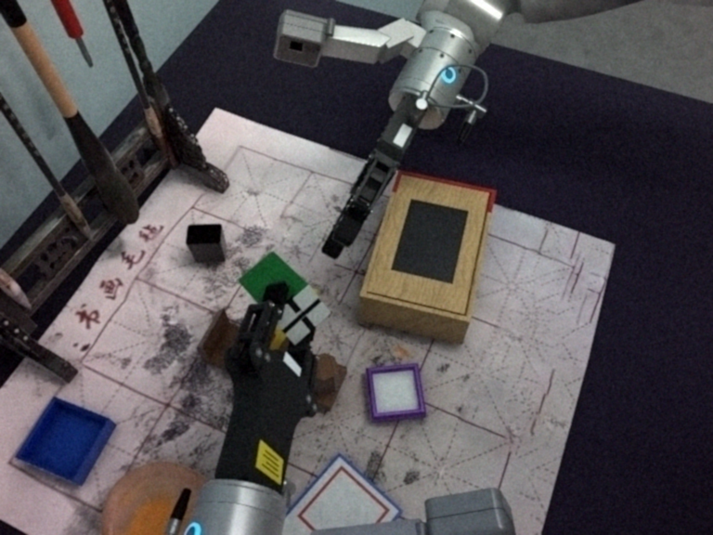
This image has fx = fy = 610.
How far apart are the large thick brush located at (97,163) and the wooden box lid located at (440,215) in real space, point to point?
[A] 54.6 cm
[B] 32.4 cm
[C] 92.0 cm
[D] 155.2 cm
[B] 32.4 cm
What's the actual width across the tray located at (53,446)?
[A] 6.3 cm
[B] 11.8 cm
[A] 6.3 cm
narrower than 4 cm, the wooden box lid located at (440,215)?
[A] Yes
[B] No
[B] No
